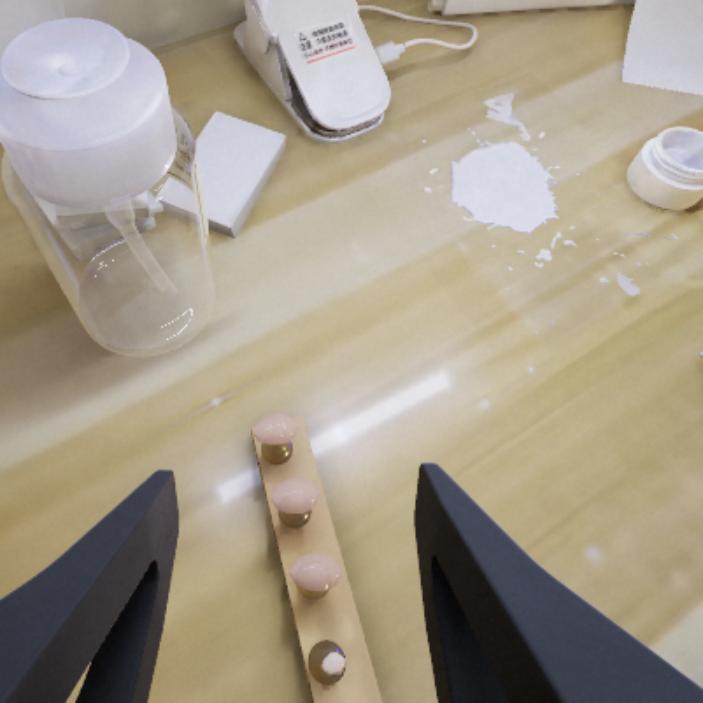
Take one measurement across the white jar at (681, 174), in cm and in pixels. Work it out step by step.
True size ≈ 3.5 cm
Edge pixels: (648, 141), (702, 195)
Size in the image = sqrt((702 - 648)^2 + (195 - 141)^2) = 76 px
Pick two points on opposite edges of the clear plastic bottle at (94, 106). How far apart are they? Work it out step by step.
True size ≈ 5.5 cm
Edge pixels: (1, 164), (161, 66)
Size in the image = sqrt((161 - 1)^2 + (164 - 66)^2) = 188 px
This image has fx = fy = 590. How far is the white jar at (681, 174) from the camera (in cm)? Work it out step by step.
Depth = focal length * true size / size in the image = 590 * 3.5 / 76 = 27.2 cm
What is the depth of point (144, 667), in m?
0.090
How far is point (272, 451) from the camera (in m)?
0.200
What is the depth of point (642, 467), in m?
0.215
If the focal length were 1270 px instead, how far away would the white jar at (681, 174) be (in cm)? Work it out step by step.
Depth = focal length * true size / size in the image = 1270 * 3.5 / 76 = 58.5 cm
